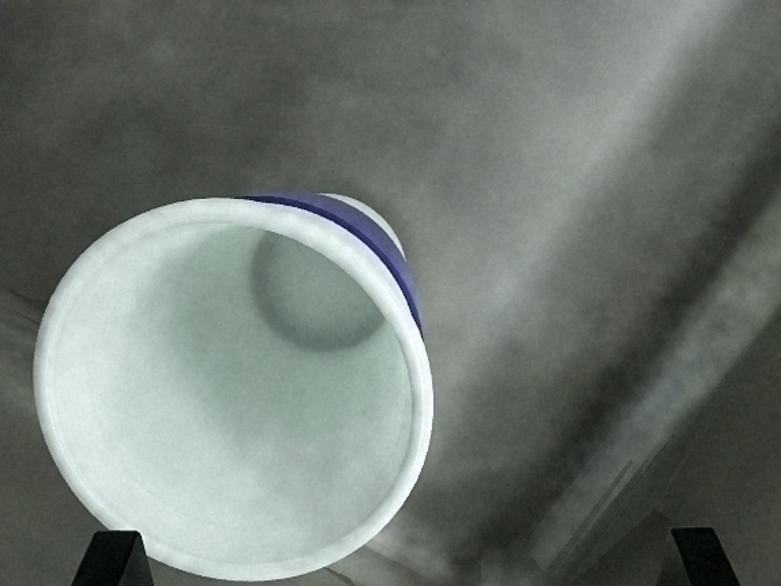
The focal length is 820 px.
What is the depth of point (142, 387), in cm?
23.0
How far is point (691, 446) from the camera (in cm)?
31.0
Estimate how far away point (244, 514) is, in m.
0.219
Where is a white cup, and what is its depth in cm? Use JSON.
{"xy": [199, 413], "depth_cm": 25.2}
